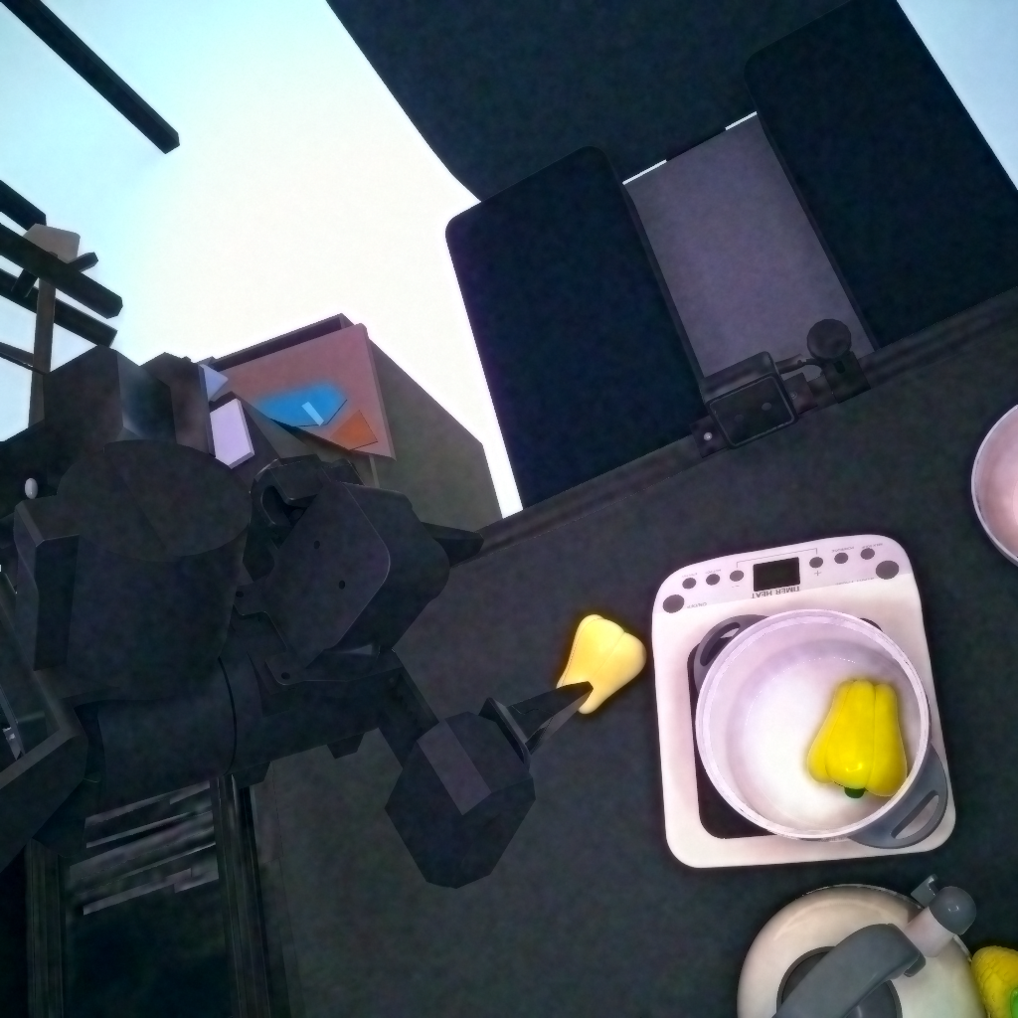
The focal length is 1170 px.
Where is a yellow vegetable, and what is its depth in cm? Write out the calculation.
Position in the image: (851, 735)
Endpoints: (856, 679), (856, 798)
Apparent span = 798 − 679 = 119 px
True span ≈ 6.1 cm
Distance = focal length × true span / apparent span = 1170 × 6.1 / 119 = 60.0 cm
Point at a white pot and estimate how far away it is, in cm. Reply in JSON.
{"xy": [763, 728], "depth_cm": 65.1}
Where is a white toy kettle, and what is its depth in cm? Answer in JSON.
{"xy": [855, 964], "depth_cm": 50.8}
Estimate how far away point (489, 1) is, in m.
1.02
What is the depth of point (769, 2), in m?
1.07
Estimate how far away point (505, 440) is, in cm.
101.9
